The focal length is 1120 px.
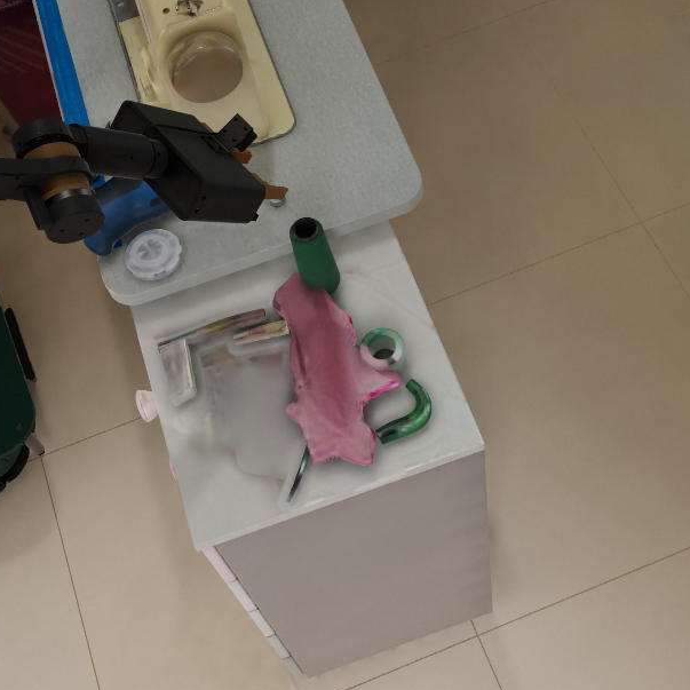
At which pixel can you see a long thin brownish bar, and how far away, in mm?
(228, 323), 1309 mm

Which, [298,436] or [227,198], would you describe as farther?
[298,436]

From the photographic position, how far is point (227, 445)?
1.25m

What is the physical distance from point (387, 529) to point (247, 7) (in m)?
0.72

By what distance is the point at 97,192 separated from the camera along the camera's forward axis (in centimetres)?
134.1

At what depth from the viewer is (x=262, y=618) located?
1463 mm

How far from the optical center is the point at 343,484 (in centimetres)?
120.6

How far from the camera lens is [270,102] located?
142.3 centimetres

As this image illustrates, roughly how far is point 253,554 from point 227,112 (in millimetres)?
521

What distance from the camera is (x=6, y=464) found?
1982 millimetres

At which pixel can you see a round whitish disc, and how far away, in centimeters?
(153, 245), 133.1 centimeters

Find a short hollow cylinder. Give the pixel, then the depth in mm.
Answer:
[380,338], 1257 mm

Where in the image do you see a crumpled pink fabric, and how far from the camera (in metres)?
[320,396], 1.232 metres

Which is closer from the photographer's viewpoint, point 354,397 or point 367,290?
point 354,397

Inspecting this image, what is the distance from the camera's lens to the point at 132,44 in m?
1.50

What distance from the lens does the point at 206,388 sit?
128.5 cm

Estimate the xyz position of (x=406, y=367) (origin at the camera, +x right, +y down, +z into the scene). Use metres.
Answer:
(0.070, 0.026, 1.264)

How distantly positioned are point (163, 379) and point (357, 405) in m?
0.24

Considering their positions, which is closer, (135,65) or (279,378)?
(279,378)

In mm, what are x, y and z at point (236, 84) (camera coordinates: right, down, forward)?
(-122, -293, 1263)

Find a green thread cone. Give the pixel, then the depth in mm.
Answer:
(311, 251), 1244 mm

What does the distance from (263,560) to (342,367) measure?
9.55 inches
